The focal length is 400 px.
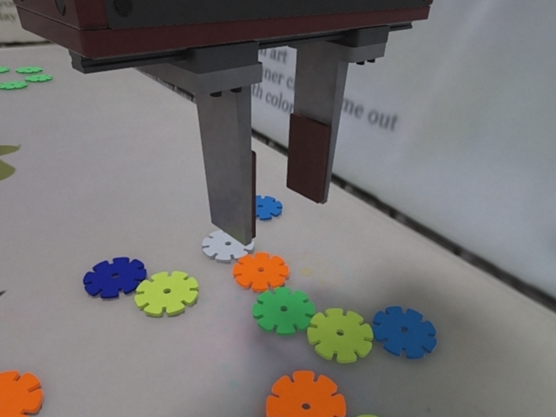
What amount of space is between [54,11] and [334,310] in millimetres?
175

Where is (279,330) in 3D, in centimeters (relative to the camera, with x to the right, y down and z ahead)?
(0.1, 6.1, 20.3)

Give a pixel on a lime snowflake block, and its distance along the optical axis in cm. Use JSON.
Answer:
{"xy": [149, 290], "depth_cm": 22.4}

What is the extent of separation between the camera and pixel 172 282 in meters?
0.231

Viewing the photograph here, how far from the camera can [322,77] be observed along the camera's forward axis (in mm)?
177

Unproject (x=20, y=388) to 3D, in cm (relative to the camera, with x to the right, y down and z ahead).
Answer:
(-10.6, 7.5, 17.4)

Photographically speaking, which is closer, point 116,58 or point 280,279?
point 116,58

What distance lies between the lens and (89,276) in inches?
9.16

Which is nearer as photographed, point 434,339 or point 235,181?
point 235,181

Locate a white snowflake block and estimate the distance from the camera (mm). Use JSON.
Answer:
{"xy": [234, 249], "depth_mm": 258}

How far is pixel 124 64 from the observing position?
10.6cm

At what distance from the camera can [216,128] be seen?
0.153 metres

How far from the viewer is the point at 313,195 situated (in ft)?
0.670

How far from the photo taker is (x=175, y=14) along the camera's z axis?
0.334 ft

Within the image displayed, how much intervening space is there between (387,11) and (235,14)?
79 millimetres

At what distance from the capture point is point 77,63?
0.101 metres

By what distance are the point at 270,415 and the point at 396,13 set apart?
0.175 metres

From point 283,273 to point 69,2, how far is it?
0.586ft
